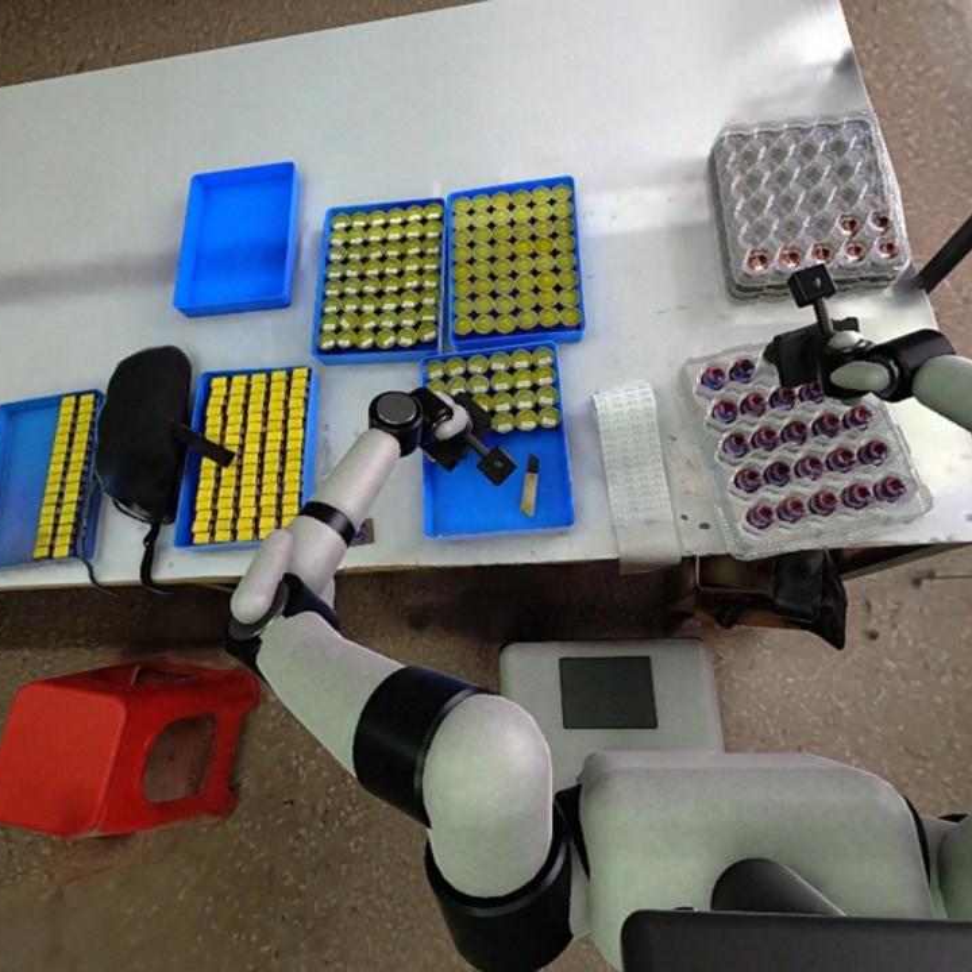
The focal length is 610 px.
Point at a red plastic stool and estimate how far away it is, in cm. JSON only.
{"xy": [58, 733], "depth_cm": 124.5}
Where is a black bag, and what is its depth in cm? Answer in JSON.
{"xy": [149, 420], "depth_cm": 101.6}
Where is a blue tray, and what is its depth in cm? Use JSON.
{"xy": [196, 421], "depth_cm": 105.6}
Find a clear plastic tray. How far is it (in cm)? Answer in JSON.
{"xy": [758, 539], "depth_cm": 83.7}
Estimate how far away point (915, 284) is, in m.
0.971
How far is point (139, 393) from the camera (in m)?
1.033
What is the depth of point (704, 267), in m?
1.036
